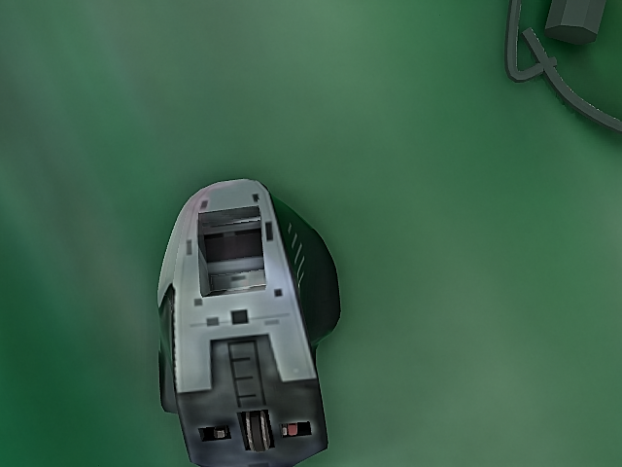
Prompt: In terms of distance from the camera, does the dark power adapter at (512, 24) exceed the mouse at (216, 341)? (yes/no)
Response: Yes

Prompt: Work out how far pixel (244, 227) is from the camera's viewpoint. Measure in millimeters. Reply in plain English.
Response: Pixel (244, 227) appears at a camera distance of 208 millimeters.

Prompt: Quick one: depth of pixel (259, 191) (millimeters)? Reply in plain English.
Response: The camera sees pixel (259, 191) at a depth of 208 millimeters.

